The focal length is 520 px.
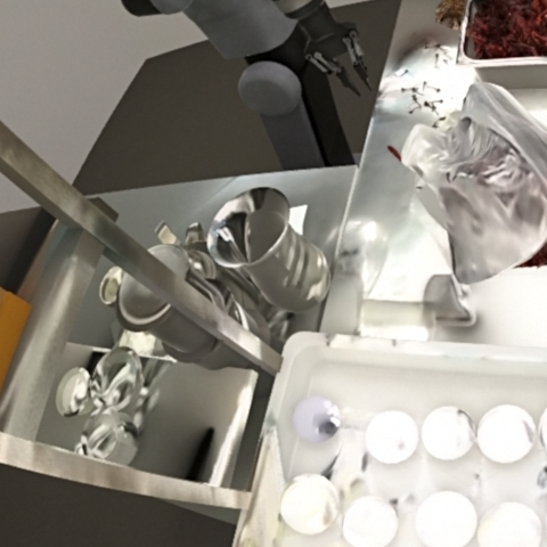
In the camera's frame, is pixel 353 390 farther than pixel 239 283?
No

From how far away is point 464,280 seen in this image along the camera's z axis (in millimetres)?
661

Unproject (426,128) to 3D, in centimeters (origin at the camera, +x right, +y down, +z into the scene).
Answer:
(24.4, -23.7, 78.6)

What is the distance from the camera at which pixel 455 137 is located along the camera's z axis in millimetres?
770

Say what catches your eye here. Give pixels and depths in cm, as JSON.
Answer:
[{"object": "steel pot", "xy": [259, 210], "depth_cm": 78.5}]

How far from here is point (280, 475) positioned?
712mm

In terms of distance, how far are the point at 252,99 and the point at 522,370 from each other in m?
0.827

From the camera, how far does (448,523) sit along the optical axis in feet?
1.772

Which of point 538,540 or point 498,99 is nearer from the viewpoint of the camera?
point 538,540

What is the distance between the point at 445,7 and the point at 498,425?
98.8cm

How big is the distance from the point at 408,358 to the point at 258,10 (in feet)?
2.420

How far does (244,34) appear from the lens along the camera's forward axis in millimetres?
1011

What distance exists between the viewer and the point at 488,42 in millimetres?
854

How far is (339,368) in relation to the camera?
774 mm

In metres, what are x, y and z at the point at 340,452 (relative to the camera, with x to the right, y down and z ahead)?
(0.091, 0.259, 0.708)

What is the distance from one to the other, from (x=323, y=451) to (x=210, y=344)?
23.3cm

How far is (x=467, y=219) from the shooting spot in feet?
2.180

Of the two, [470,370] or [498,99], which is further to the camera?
[498,99]
